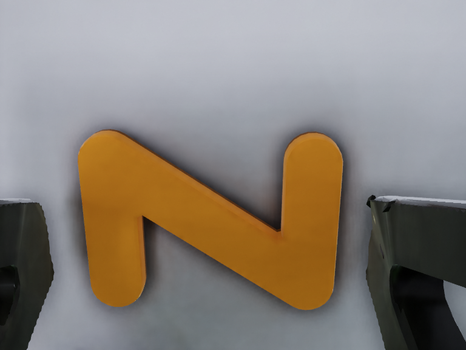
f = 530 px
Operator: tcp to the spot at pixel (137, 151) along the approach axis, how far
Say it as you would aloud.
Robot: Five millimetres.
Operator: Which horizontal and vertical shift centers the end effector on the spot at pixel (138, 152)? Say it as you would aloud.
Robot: Eleven millimetres to the left and twelve millimetres up.
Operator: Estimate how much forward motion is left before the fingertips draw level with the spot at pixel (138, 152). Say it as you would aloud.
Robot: Five millimetres.
